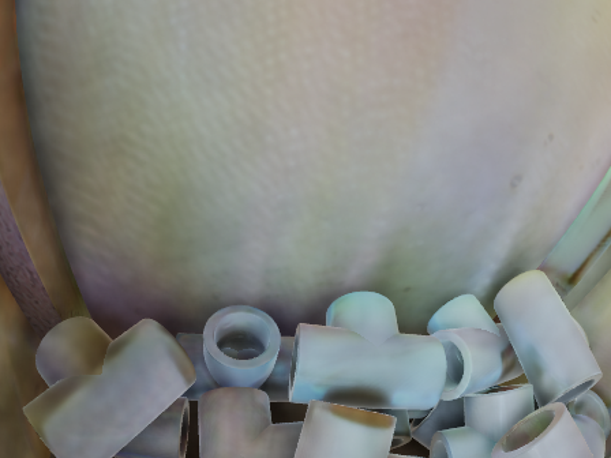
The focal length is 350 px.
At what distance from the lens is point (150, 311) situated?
14.9 cm

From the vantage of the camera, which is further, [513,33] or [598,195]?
[598,195]

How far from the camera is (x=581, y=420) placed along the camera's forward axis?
0.314ft

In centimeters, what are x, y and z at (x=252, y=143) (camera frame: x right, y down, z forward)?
(-1.6, -2.6, 10.3)

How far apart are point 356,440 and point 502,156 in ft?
0.373

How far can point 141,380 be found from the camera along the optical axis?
0.327 feet

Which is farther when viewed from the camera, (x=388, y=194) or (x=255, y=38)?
(x=388, y=194)

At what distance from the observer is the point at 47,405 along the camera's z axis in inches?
3.07

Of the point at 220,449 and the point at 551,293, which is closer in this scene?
the point at 220,449

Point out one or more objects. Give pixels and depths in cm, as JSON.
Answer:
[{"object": "tee fitting", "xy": [524, 303], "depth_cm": 13.7}]

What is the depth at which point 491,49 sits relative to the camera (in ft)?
0.292

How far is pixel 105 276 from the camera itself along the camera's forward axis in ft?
0.426

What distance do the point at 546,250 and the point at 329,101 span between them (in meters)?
0.145

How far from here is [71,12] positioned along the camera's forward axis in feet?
0.216

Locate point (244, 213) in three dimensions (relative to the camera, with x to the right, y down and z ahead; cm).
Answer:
(-2.1, -0.6, 12.0)

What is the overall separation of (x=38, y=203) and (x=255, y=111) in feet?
0.260

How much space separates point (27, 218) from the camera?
86mm

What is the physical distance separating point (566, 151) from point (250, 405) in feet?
0.565
